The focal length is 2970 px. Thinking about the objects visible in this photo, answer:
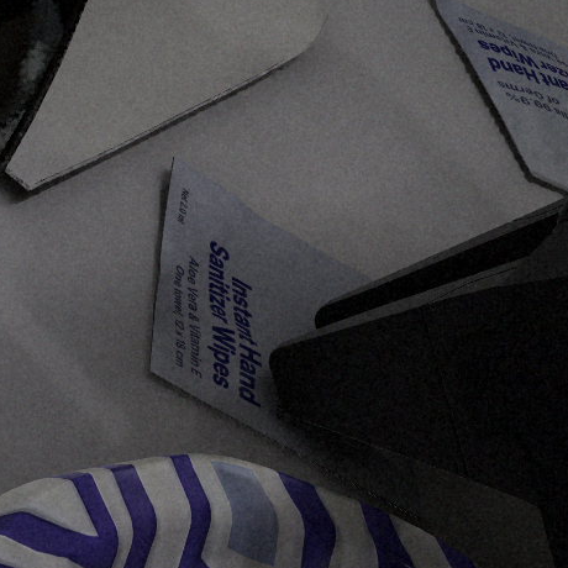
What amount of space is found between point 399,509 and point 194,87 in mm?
92

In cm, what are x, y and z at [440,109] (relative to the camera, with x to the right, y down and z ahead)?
(3.1, -3.5, 58.9)

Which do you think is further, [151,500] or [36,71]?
[151,500]

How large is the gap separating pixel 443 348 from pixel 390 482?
0.04 meters

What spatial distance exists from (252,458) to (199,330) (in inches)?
1.01

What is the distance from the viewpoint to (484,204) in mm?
573

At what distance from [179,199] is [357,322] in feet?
0.18

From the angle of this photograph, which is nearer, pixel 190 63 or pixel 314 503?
pixel 314 503

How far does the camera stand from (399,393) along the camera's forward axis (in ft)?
1.48

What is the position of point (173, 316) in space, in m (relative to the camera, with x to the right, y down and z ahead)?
(-0.018, 0.005, 0.474)

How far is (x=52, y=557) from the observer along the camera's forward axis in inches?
13.83

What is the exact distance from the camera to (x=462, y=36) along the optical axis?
0.61 meters

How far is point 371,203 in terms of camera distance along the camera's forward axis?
544mm

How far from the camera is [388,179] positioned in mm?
555

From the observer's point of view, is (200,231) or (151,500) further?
(200,231)

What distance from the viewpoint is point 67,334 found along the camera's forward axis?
1.489 ft

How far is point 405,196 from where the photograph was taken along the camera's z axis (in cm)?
55.5
